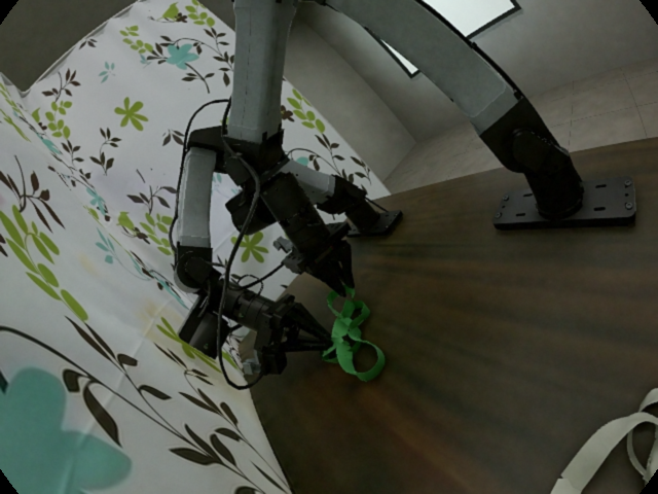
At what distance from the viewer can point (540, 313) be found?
7.85 inches

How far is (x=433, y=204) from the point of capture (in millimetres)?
526

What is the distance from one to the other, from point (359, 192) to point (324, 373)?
396 mm

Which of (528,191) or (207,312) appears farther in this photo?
(207,312)

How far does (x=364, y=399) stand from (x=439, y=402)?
0.100 m

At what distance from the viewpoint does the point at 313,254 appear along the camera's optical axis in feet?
1.220

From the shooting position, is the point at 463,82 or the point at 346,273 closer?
the point at 463,82

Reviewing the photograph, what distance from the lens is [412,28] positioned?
180 mm

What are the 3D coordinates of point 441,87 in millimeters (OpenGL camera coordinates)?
(106, 149, -212)

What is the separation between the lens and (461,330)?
26.4 centimetres

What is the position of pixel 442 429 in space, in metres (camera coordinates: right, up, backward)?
(0.101, -0.163, -0.191)

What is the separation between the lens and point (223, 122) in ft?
1.023

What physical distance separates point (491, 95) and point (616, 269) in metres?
0.200

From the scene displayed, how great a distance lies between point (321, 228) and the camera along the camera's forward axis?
1.259ft

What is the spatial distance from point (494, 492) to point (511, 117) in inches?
12.21

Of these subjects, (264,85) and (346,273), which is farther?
(346,273)

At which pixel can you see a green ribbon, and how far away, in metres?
(341, 359), 0.337 metres

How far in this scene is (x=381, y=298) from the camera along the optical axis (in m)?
0.423
